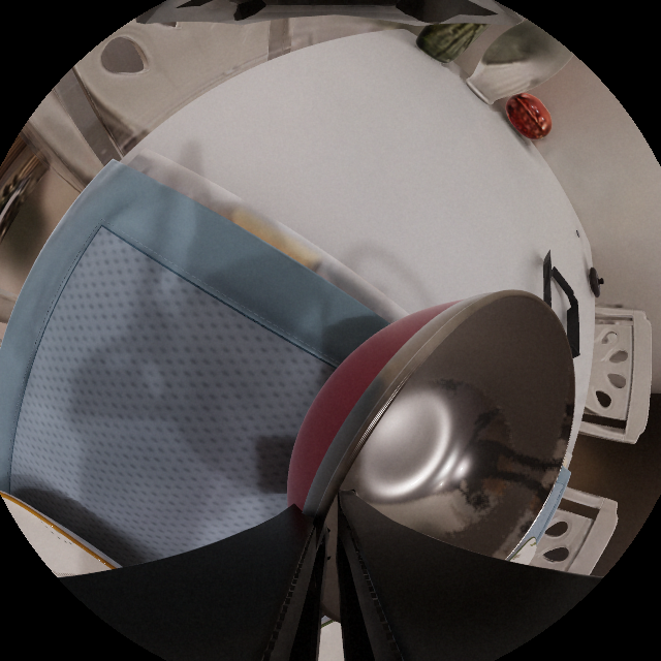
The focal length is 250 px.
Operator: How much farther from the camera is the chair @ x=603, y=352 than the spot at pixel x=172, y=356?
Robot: about 29.2 centimeters
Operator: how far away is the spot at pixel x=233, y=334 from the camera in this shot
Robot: about 11.5 centimeters
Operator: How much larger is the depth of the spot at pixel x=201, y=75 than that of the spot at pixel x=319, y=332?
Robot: about 3.0 centimeters
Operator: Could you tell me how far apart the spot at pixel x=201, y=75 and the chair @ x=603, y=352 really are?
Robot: about 98.1 centimeters
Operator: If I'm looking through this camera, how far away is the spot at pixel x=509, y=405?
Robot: about 9.7 centimeters
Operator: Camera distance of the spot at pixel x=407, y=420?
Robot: about 10.3 centimeters
